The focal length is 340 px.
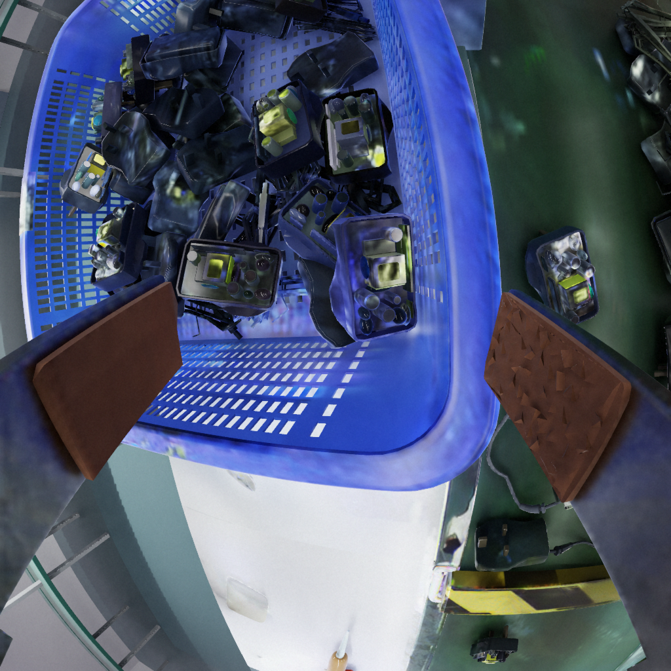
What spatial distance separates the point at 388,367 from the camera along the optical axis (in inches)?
8.56

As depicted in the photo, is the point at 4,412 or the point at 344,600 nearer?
the point at 4,412

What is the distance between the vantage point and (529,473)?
0.263m

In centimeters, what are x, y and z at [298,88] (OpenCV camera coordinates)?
(-2.7, -18.2, 20.1)

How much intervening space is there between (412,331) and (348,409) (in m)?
0.106

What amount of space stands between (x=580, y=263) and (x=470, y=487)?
21.6cm

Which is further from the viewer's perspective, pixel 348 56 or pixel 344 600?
pixel 344 600

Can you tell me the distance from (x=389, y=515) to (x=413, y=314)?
219 mm

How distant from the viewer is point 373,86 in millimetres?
237

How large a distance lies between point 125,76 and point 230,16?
0.117 metres

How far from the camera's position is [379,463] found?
0.462ft

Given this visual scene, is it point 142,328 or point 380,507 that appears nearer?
point 142,328

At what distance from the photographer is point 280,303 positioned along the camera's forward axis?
29.6 cm

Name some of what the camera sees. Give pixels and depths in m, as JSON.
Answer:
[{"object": "yellow black striped barrier", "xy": [578, 593], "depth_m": 0.228}, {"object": "black electronic module", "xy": [509, 542], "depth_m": 0.247}]

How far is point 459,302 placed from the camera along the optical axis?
4.74 inches

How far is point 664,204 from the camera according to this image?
183 mm

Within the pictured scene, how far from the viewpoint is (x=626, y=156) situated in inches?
7.43

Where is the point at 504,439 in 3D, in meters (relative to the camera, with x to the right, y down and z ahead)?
(0.151, 0.093, 0.267)
